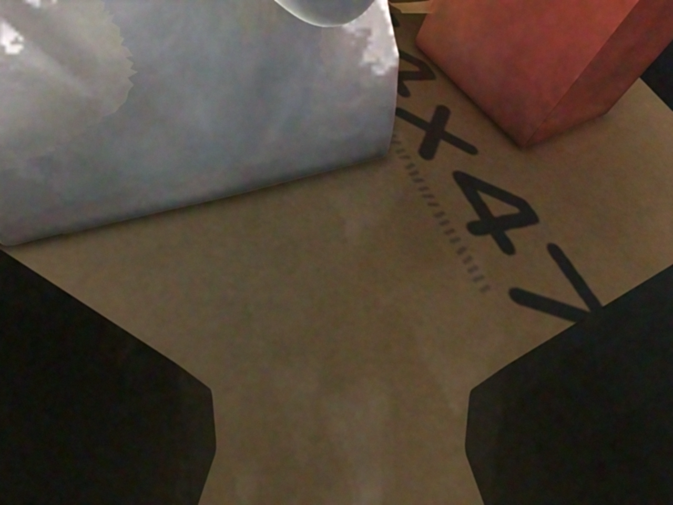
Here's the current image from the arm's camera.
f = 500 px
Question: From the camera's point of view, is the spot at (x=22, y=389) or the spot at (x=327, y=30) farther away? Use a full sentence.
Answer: Depth comparison of the spot at (x=327, y=30) and the spot at (x=22, y=389): the farther is the spot at (x=327, y=30).

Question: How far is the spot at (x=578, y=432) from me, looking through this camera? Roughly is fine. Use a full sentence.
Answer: In camera coordinates, the spot at (x=578, y=432) has a depth of 2 inches.

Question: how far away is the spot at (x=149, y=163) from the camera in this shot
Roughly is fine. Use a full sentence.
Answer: The picture puts the spot at (x=149, y=163) at a depth of 7 inches.

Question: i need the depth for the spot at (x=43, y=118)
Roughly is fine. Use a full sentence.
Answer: Measured from the camera, the spot at (x=43, y=118) is 6 inches away.

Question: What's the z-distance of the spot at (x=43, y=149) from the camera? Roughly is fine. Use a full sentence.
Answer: The depth of the spot at (x=43, y=149) is 6 inches.

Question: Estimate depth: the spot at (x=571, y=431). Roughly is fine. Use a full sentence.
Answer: The range from the camera to the spot at (x=571, y=431) is 2 inches.

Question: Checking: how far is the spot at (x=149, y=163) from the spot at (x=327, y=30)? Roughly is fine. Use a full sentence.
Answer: The distance from the spot at (x=149, y=163) to the spot at (x=327, y=30) is 3 inches.

